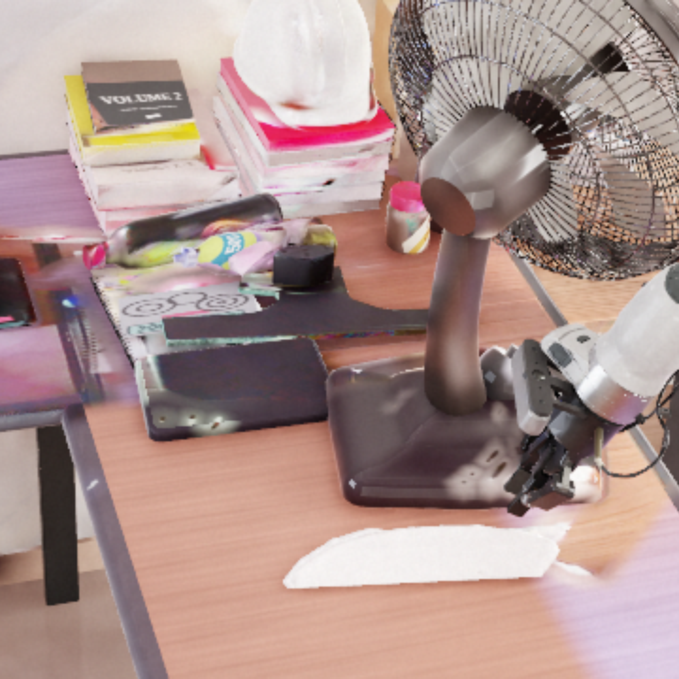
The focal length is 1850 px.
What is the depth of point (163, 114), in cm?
276.8
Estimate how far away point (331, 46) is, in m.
2.73
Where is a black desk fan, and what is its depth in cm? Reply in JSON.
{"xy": [453, 430], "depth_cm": 232.1}
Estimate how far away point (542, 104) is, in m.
2.19
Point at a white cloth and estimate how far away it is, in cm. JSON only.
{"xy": [404, 557], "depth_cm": 219.0}
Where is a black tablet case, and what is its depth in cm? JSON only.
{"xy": [259, 393], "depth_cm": 241.7}
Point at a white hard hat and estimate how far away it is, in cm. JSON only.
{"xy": [321, 48], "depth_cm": 272.6}
